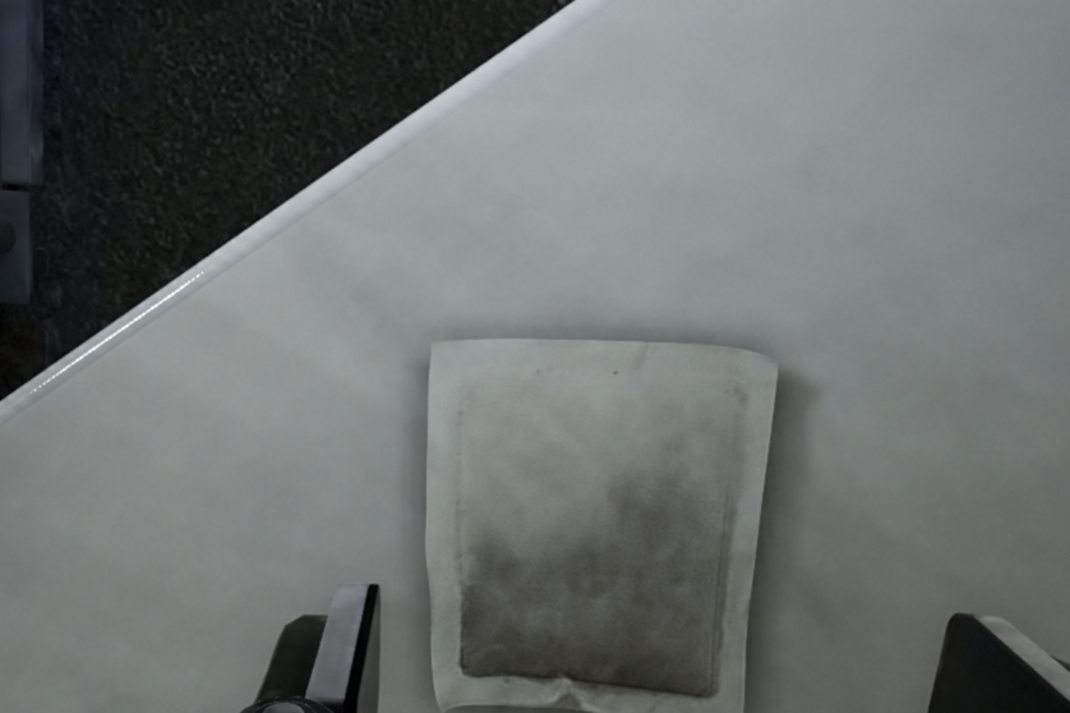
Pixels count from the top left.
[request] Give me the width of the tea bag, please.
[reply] About 6.4 cm, judging by the image.
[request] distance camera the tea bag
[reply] Estimated at 19.3 cm.
